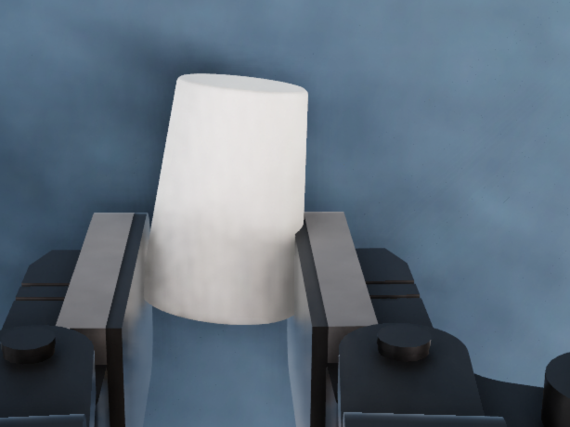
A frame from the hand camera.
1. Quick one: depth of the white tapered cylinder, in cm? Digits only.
14.1
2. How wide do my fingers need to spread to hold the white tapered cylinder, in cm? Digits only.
1.8
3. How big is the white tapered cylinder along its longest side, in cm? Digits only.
2.9
